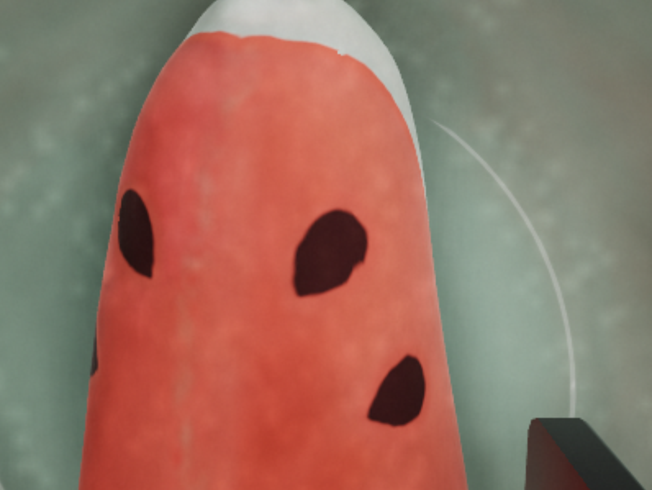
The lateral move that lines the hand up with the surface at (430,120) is 2.5 cm to the right.
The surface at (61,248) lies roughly 4.6 cm from the fingertips.
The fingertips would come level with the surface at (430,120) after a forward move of 1.7 cm.
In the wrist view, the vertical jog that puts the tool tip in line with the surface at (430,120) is 4.6 cm up.
